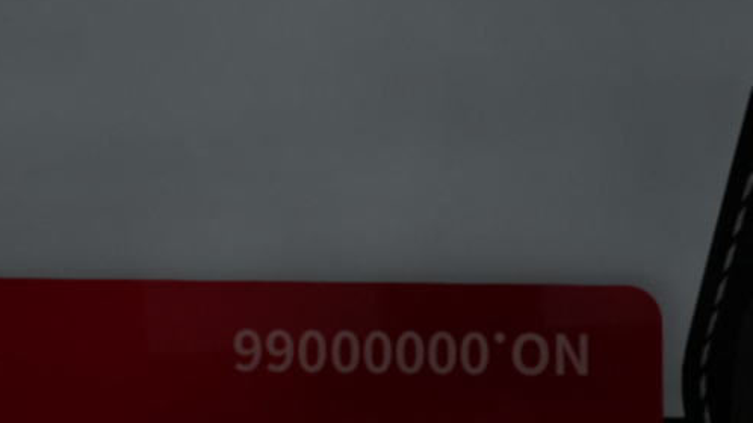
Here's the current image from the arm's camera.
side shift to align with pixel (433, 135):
1 in right
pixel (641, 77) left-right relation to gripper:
right
